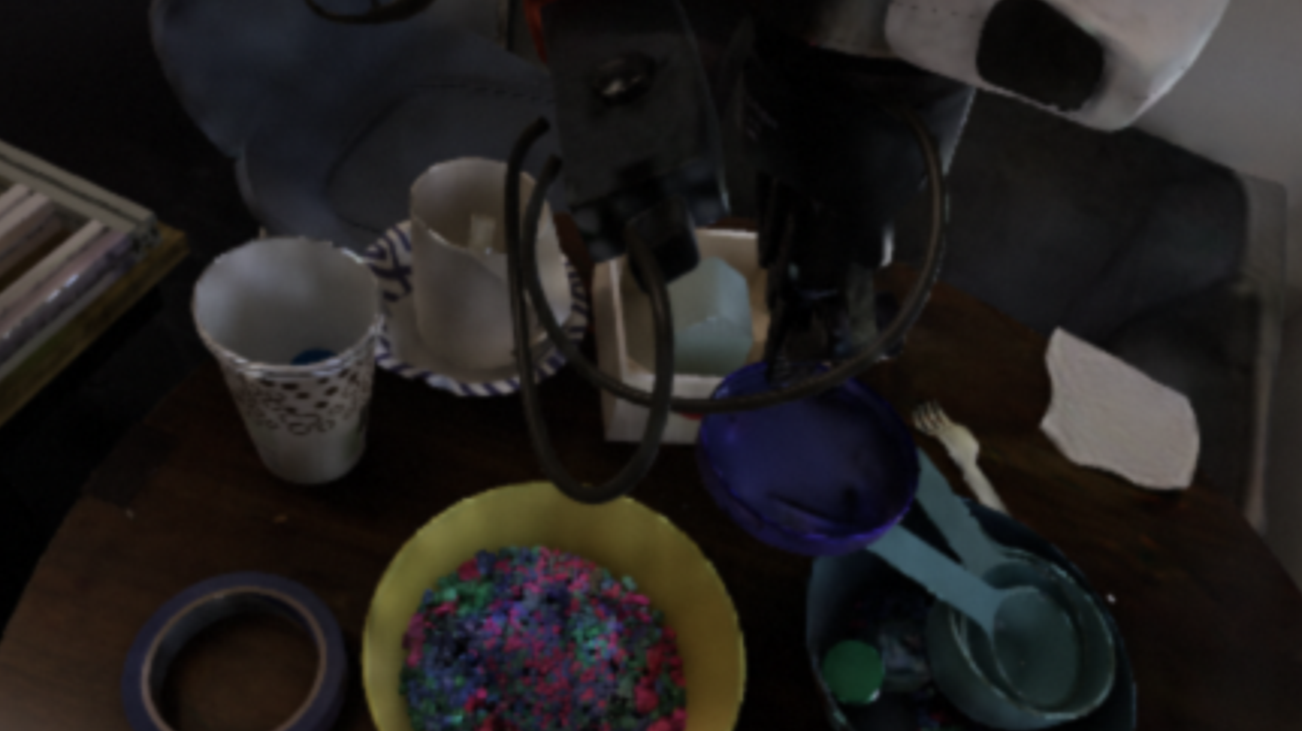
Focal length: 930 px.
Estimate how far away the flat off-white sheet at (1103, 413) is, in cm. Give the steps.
Actual size ~ 11.1 cm
Edges: (1051, 386), (1195, 462)
Size in the image = sqrt((1195 - 1051)**2 + (462 - 386)**2) = 163 px
Depth = focal length * actual size / size in the image = 930 * 11.1 / 163 = 63.3 cm
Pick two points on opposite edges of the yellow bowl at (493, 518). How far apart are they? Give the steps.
Actual size ~ 17.5 cm
Edges: (365, 626), (739, 701)
Size in the image = sqrt((739 - 365)**2 + (701 - 626)**2) = 381 px
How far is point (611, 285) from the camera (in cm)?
57.2
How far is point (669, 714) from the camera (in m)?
0.453
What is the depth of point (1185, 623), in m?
0.577
